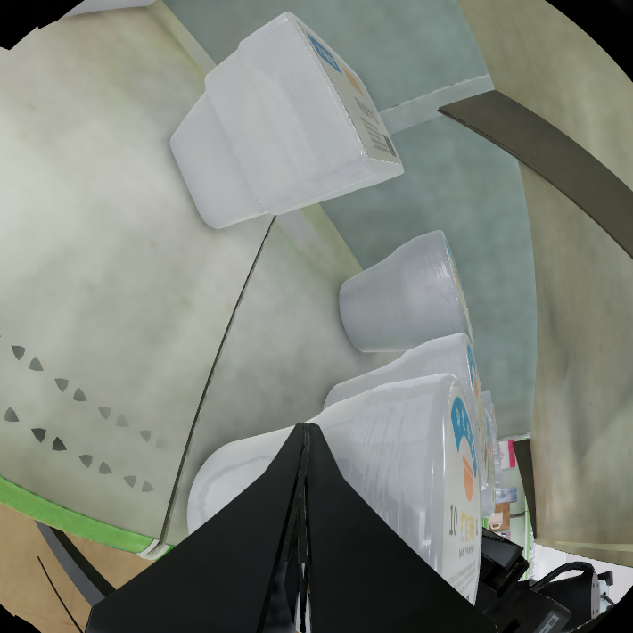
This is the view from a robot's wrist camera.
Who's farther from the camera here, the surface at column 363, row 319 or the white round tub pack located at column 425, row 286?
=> surface at column 363, row 319
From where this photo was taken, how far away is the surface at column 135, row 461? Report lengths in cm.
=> 12.8
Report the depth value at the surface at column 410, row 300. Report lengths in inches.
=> 12.0
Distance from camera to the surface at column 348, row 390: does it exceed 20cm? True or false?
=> True
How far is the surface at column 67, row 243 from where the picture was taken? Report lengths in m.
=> 0.122
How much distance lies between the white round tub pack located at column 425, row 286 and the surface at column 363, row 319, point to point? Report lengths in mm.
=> 83
